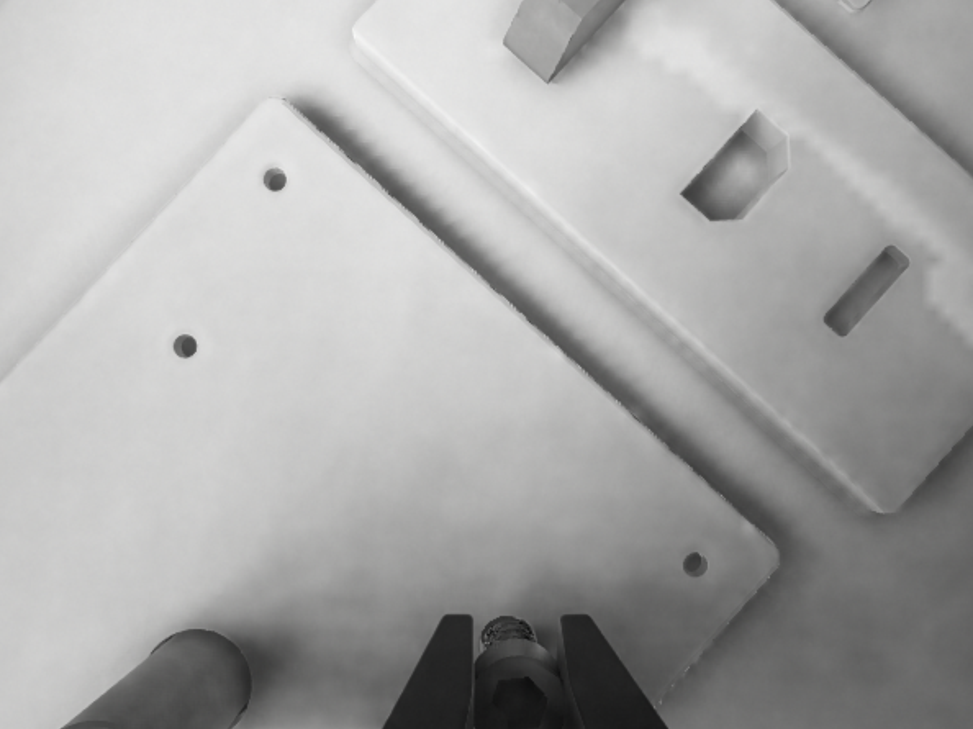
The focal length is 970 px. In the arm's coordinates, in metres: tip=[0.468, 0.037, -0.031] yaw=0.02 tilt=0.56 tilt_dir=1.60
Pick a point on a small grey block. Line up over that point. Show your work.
Small grey block: pixel (582, 7)
Spot straight below the gripper: (501, 610)
Offset right in the picture ≈ 0.011 m
Offset up in the picture ≈ 0.090 m
Picture right, in the arm's axes = (cos(yaw), sin(yaw)) = (cos(0.02), sin(0.02)) = (1.000, 0.020)
Picture up, in the arm's axes = (-sin(yaw), cos(yaw)) = (-0.020, 1.000)
Move = offset right × picture right + offset up × picture up = 0.011 × (1.000, 0.020) + 0.090 × (-0.020, 1.000) = (0.009, 0.090) m
New position = tip + move = (0.468, 0.037) + (0.009, 0.090) = (0.477, 0.127) m
Distance to move = √(0.009² + 0.090²) = 0.090 m
Lined up before moving (within 0.02 m)? 0.090 ≥ 0.02, so no
